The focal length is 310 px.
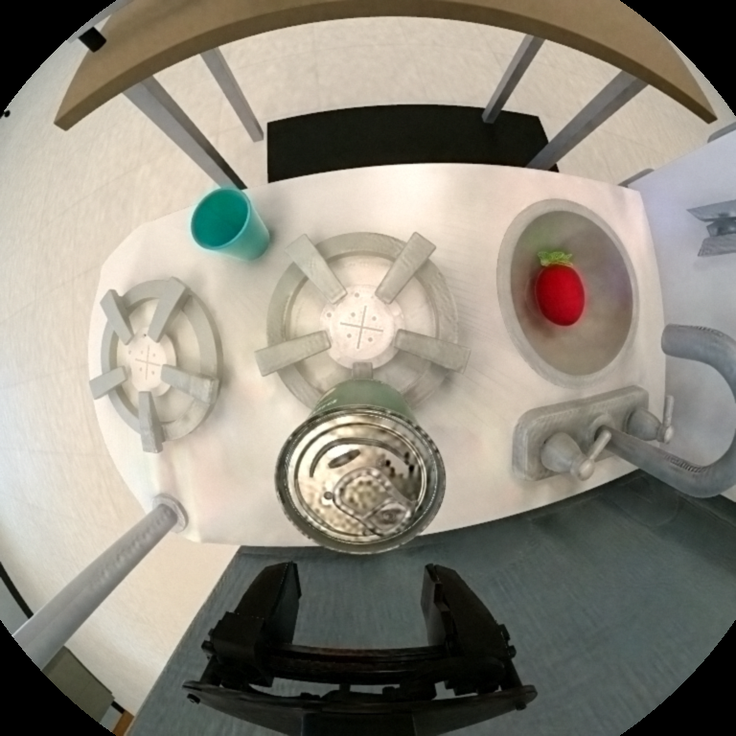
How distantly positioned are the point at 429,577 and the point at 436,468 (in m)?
0.044

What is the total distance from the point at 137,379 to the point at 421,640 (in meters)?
0.297

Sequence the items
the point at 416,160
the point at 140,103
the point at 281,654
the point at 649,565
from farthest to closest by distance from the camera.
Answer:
1. the point at 416,160
2. the point at 140,103
3. the point at 649,565
4. the point at 281,654

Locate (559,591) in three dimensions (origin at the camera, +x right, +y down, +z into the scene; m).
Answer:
(0.157, 0.184, 0.170)

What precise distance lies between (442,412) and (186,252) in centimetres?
23.3

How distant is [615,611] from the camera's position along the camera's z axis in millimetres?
122

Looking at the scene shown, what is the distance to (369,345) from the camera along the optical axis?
0.648ft

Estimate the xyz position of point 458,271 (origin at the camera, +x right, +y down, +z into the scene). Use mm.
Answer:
(65, -69, 205)

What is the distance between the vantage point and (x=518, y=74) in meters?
0.416

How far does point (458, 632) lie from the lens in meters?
0.066

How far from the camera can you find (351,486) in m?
0.117

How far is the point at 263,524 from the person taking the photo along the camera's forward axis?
22.5cm

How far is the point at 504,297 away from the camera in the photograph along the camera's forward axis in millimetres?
206

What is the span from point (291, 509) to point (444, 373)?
0.131 m

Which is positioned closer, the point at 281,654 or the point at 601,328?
the point at 281,654

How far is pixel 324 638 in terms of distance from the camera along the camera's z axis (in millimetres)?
170

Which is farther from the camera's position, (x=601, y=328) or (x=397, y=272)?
(x=601, y=328)
